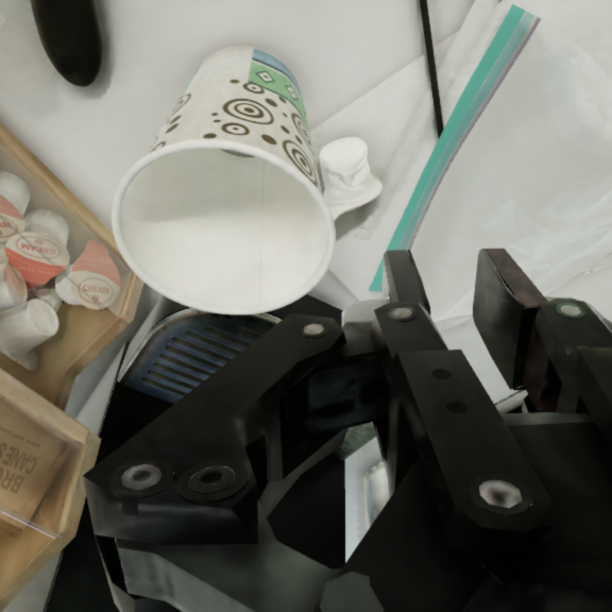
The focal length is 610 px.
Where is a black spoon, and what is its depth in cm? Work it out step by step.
Pixel: (72, 28)
Opposite edges: (42, 46), (101, 34)
Size in the image = sqrt((101 - 42)^2 + (46 - 34)^2) = 60 px
Actual size: about 2.9 cm
Depth = focal length * actual size / size in the image = 610 * 2.9 / 60 = 29.5 cm
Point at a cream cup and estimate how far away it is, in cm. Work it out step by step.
Pixel: (15, 336)
Opposite edges: (5, 355), (38, 299)
Size in the image = sqrt((38 - 5)^2 + (355 - 299)^2) = 65 px
Actual size: about 3.9 cm
Depth = focal length * actual size / size in the image = 610 * 3.9 / 65 = 36.6 cm
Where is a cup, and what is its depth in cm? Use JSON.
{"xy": [210, 207], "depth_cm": 31.0}
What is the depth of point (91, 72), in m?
0.30
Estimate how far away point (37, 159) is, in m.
0.35
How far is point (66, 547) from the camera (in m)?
0.36
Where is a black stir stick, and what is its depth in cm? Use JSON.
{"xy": [427, 33], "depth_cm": 29.2}
